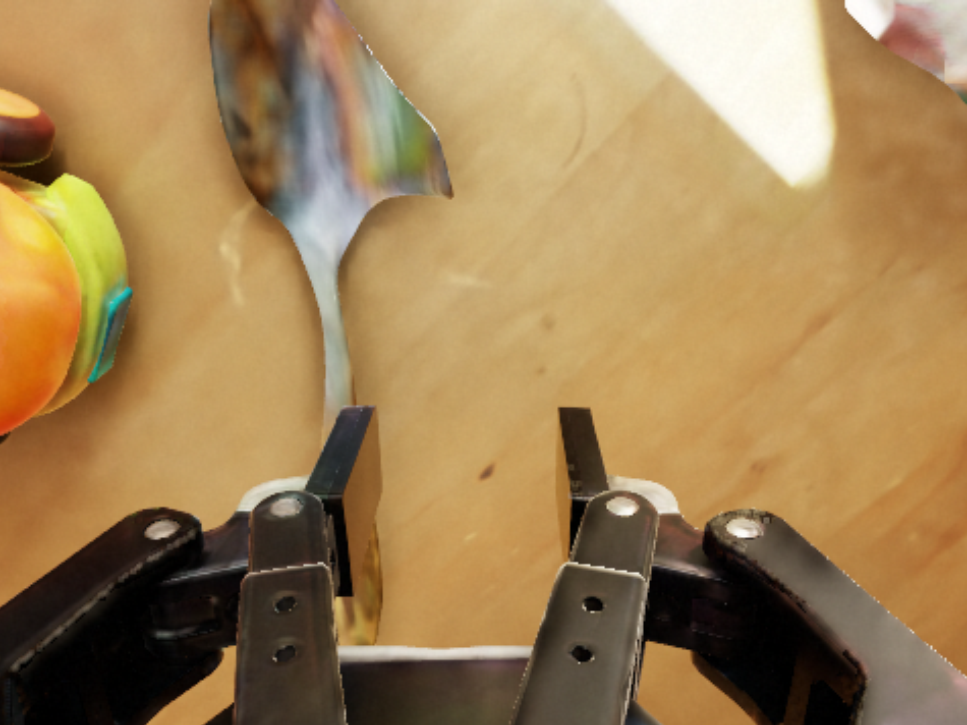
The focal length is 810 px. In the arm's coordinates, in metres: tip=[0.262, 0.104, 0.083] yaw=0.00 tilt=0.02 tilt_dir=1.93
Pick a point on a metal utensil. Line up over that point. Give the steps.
Metal utensil: pixel (300, 60)
Going straight down, the gripper lands at: (479, 341)
Offset right in the image ≈ -0.044 m
Offset up in the image ≈ 0.077 m
Image right, in the arm's axes = (cos(yaw), sin(yaw)) = (cos(0.00), sin(0.00)) = (1.000, 0.000)
Image up, in the arm's axes = (-sin(yaw), cos(yaw)) = (0.000, 1.000)
Move = offset right × image right + offset up × image up = -0.044 × (1.000, 0.000) + 0.077 × (0.000, 1.000) = (-0.044, 0.077) m
Goal = tip + move = (0.262, 0.104) + (-0.044, 0.077) = (0.218, 0.181) m
Length of the move = √((-0.044)² + 0.077²) = 0.089 m
Lined up before the move (within 0.02 m)? 0.089 ≥ 0.02, so no
